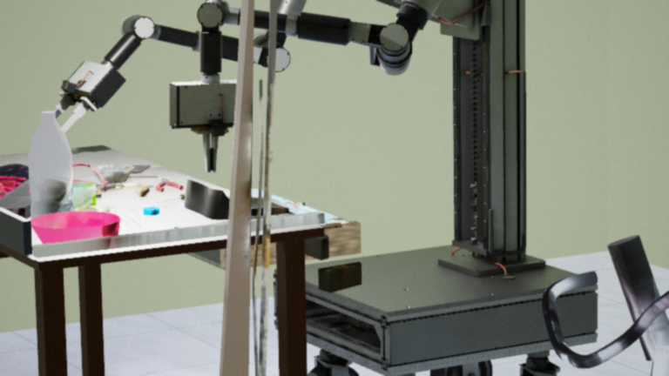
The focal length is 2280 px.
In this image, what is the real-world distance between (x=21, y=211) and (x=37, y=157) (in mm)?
135

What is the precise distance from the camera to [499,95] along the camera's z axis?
500.4cm

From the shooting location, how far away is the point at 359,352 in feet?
15.969

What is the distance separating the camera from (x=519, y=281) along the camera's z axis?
16.362ft

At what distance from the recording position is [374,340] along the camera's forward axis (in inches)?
197.53

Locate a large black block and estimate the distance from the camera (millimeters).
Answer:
(218, 201), 4278 millimeters

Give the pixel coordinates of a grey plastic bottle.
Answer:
[54,190]

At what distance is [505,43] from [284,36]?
0.570m

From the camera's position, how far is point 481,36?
16.563 feet

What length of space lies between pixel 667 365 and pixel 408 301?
2.653ft

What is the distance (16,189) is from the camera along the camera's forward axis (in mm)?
4501

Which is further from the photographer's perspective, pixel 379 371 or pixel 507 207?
pixel 507 207

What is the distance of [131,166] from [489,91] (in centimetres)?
82.2

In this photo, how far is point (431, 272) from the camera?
508.9 cm

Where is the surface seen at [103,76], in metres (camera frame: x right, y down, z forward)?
(-0.504, -0.244, 4.976)

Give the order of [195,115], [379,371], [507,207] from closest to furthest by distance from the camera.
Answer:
[195,115] < [379,371] < [507,207]

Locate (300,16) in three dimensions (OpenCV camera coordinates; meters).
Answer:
(-0.064, -0.330, 4.374)

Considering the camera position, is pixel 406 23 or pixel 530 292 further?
pixel 530 292

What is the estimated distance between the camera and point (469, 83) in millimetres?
5104
